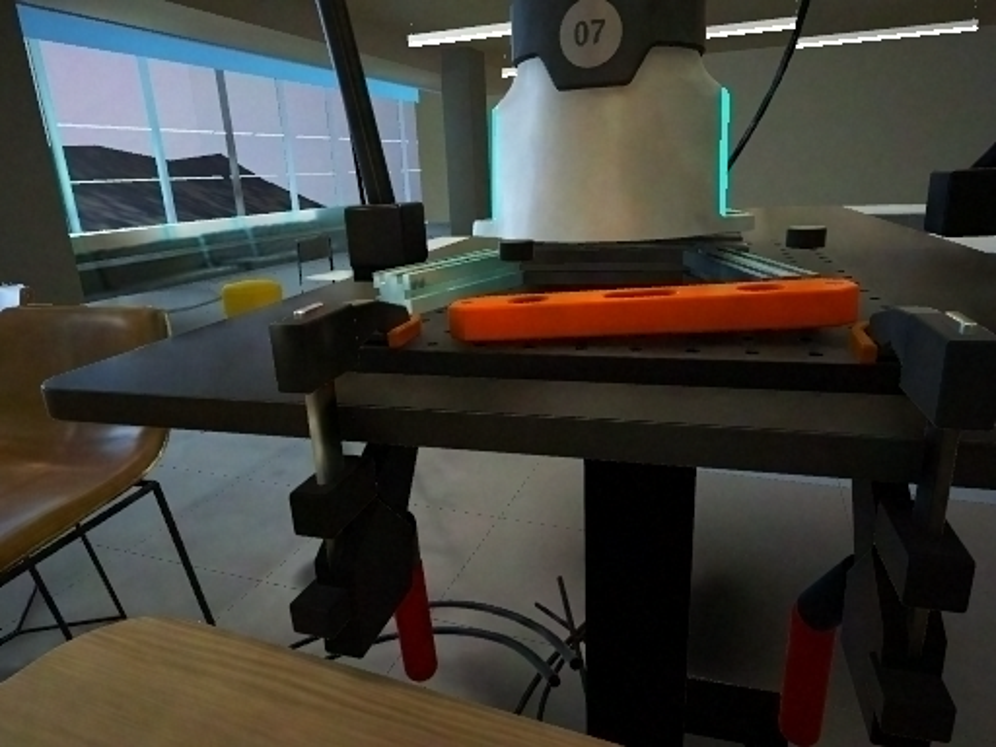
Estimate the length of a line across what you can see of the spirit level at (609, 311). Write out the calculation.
Real size ≈ 18.6 cm
Edges: (449, 318), (857, 301)
Size in pixels = sqrt((857 - 449)^2 + (318 - 301)^2) = 408 px
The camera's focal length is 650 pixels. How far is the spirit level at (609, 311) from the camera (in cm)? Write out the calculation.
Depth = focal length * real size / size in pixels = 650 * 18.6 / 408 = 29.6 cm
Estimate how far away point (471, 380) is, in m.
0.314
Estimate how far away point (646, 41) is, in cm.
35.4
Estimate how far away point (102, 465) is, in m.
1.139
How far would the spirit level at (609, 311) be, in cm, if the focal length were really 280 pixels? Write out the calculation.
Depth = focal length * real size / size in pixels = 280 * 18.6 / 408 = 12.8 cm
